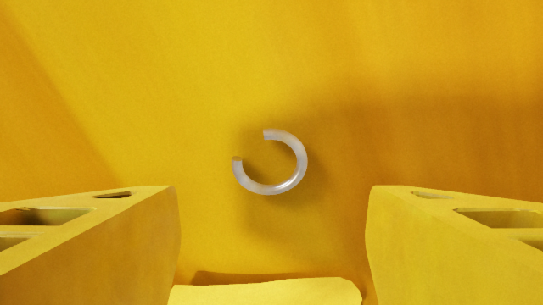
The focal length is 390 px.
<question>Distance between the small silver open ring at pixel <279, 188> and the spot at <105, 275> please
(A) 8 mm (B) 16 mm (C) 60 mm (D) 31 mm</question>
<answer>C</answer>
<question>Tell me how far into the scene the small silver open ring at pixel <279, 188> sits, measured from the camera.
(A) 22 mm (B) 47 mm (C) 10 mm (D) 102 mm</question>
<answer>D</answer>
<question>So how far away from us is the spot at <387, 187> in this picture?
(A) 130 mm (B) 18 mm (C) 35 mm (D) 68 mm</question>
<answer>D</answer>
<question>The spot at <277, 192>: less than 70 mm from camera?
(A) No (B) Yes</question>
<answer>A</answer>
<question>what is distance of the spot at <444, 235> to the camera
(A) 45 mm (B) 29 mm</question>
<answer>A</answer>
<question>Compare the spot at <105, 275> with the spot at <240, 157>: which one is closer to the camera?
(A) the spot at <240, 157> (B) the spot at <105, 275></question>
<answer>B</answer>
